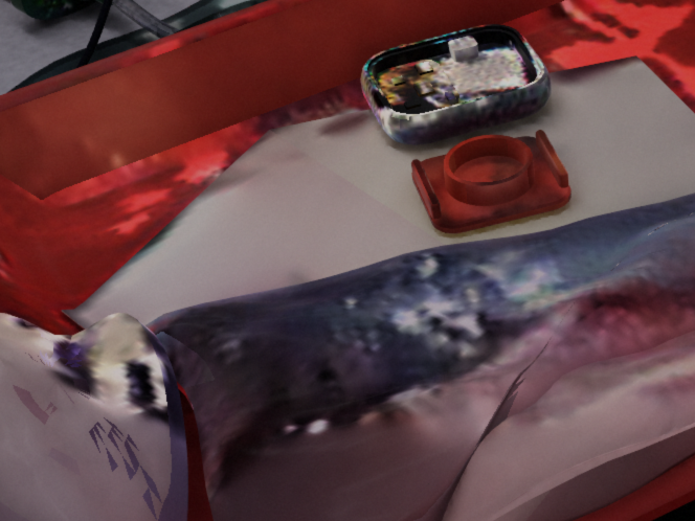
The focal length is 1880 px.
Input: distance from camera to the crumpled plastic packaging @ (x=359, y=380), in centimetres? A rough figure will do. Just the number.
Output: 40
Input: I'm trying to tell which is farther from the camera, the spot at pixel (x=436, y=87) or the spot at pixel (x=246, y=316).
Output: spot at pixel (x=436, y=87)
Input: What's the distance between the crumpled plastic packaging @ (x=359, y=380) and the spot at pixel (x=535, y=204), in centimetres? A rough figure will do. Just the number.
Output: 8
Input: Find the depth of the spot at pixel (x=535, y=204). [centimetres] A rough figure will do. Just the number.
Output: 45
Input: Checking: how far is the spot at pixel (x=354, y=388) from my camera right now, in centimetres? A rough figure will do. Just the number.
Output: 40
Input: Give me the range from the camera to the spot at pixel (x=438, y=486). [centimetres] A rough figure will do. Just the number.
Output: 37
